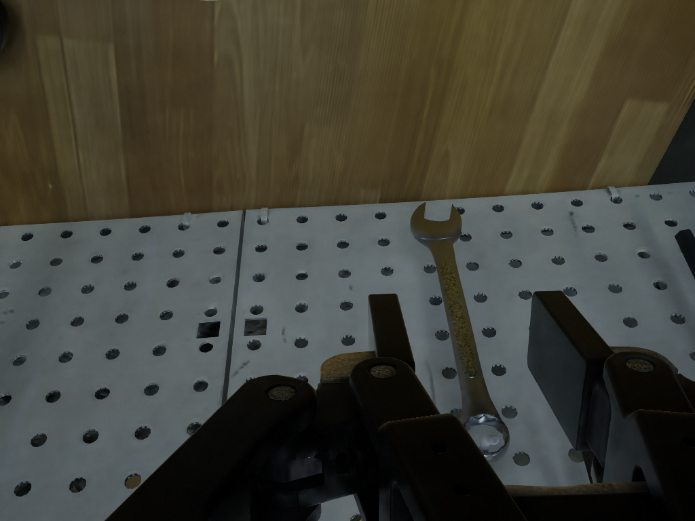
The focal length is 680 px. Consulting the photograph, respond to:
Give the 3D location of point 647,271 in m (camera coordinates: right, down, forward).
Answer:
(0.173, 0.006, 0.391)

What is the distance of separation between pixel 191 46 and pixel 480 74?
0.163 m

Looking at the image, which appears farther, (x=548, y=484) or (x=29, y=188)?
(x=29, y=188)

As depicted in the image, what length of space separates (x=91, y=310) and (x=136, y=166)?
9.5 centimetres

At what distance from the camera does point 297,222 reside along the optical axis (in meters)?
0.435

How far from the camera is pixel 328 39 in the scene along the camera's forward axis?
0.372 meters

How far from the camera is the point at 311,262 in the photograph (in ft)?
1.341

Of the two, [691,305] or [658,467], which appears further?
[691,305]

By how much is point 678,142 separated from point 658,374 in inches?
53.28

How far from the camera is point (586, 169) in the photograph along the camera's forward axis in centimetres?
43.9

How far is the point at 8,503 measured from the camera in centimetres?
30.5

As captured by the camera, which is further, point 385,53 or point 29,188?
point 29,188

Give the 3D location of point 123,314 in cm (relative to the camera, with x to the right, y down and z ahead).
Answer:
(-12.7, 3.1, 38.6)

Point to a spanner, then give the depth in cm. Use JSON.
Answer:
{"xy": [434, 239], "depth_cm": 36.6}

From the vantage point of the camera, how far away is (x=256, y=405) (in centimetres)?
11.3

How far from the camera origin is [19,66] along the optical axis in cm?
37.5

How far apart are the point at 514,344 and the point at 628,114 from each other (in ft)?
0.545

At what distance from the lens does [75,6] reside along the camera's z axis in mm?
354
